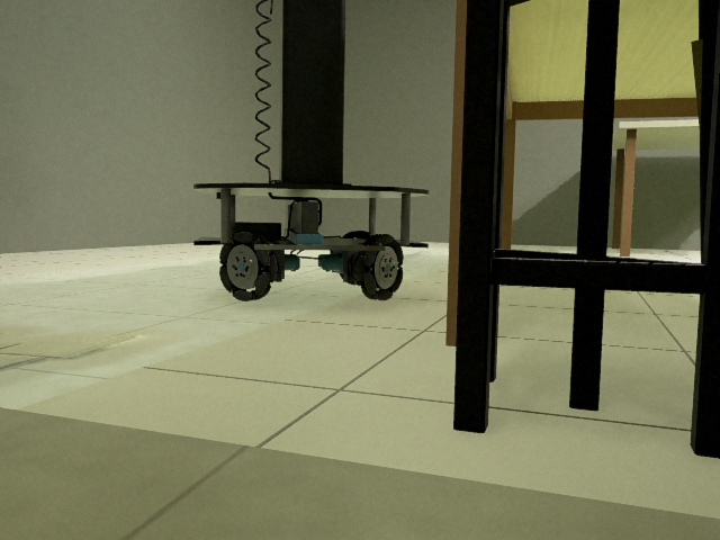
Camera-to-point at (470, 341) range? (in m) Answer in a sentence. The picture puts the point at (470, 341) at a depth of 0.59 metres.
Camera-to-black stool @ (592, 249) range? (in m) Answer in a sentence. The picture puts the black stool @ (592, 249) at a depth of 0.66 metres.
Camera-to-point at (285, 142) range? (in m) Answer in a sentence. The picture puts the point at (285, 142) at a depth of 1.42 metres.
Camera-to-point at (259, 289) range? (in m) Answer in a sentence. The picture puts the point at (259, 289) at a depth of 1.31 metres.
